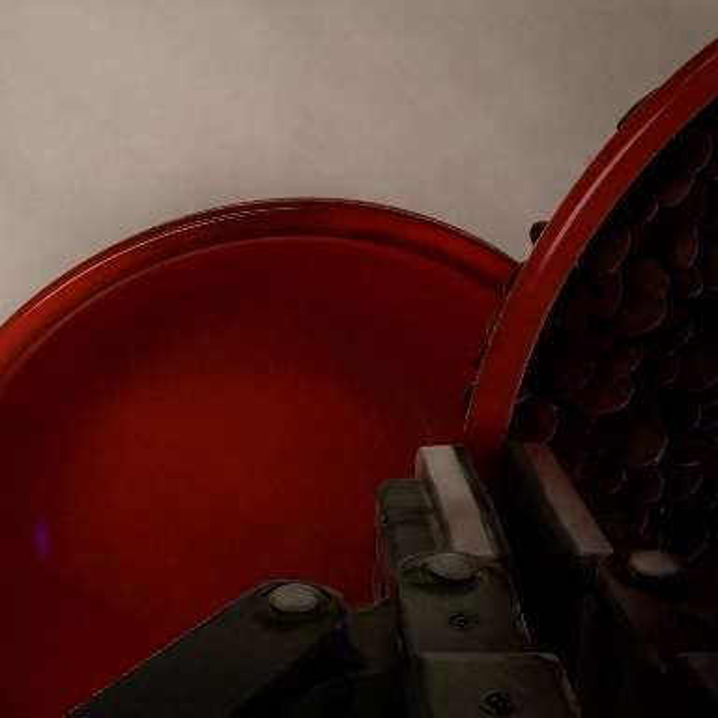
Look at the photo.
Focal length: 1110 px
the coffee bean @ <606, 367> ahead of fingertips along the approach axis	0.03 m.
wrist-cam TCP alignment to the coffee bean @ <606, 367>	Right 0.03 m, then up 0.01 m.
